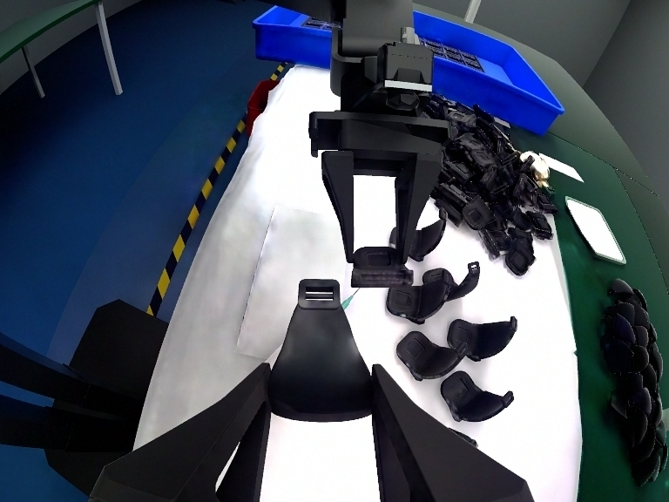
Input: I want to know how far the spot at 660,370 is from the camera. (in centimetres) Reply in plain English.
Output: 28.0 centimetres from the camera.
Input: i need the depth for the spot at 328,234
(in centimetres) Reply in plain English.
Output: Maybe 35.8 centimetres.
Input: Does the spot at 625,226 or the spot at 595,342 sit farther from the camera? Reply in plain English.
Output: I'd go with the spot at 625,226.
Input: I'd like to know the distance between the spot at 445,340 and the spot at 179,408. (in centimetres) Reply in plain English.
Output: Just about 27.2 centimetres.
